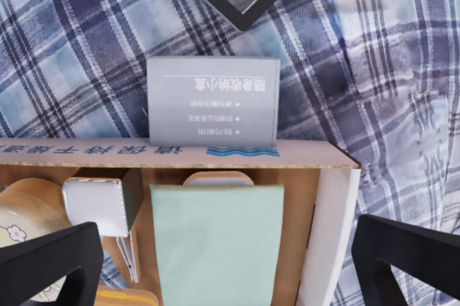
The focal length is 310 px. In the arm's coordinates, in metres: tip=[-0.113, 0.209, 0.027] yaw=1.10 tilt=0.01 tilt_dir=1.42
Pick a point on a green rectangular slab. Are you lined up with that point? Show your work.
Green rectangular slab: at (196, 262)
Going straight down, the gripper lands at: (221, 142)
Offset right in the picture ~ -0.016 m
Offset up in the picture ~ -0.069 m
Picture right, in the arm's axes = (cos(yaw), sin(yaw)) = (cos(1.10), sin(1.10)) = (0.454, 0.891)
Picture up, in the arm's axes = (-sin(yaw), cos(yaw)) = (-0.891, 0.454)
Move = offset right * picture right + offset up * picture up = -0.016 * (0.454, 0.891) + (-0.069) * (-0.891, 0.454) = (0.054, -0.046) m
Target = tip + move = (-0.113, 0.209) + (0.054, -0.046) = (-0.059, 0.163) m
Length of the move = sqrt(0.054**2 + (-0.046)**2) = 0.071 m
Lined up (within 0.02 m)? 0.071 >= 0.02, so no
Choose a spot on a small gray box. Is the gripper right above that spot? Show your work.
Small gray box: at (218, 103)
Going straight down, the gripper lands at: (221, 142)
Offset right in the picture ~ -0.002 m
Offset up in the picture ~ 0.025 m
Picture right, in the arm's axes = (cos(yaw), sin(yaw)) = (cos(1.10), sin(1.10)) = (0.454, 0.891)
Picture up, in the arm's axes = (-sin(yaw), cos(yaw)) = (-0.891, 0.454)
Move = offset right * picture right + offset up * picture up = -0.002 * (0.454, 0.891) + 0.025 * (-0.891, 0.454) = (-0.023, 0.010) m
Target = tip + move = (-0.113, 0.209) + (-0.023, 0.010) = (-0.136, 0.219) m
Length of the move = sqrt((-0.023)**2 + 0.010**2) = 0.025 m
Lined up (within 0.02 m)? 0.025 >= 0.02, so no
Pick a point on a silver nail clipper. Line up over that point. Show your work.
Silver nail clipper: at (130, 259)
Going straight down, the gripper lands at: (221, 142)
Offset right in the picture ~ -0.060 m
Offset up in the picture ~ -0.079 m
Picture right, in the arm's axes = (cos(yaw), sin(yaw)) = (cos(1.10), sin(1.10)) = (0.454, 0.891)
Picture up, in the arm's axes = (-sin(yaw), cos(yaw)) = (-0.891, 0.454)
Move = offset right * picture right + offset up * picture up = -0.060 * (0.454, 0.891) + (-0.079) * (-0.891, 0.454) = (0.043, -0.089) m
Target = tip + move = (-0.113, 0.209) + (0.043, -0.089) = (-0.070, 0.120) m
Length of the move = sqrt(0.043**2 + (-0.089)**2) = 0.099 m
Lined up already (within 0.02 m)? 0.099 >= 0.02, so no
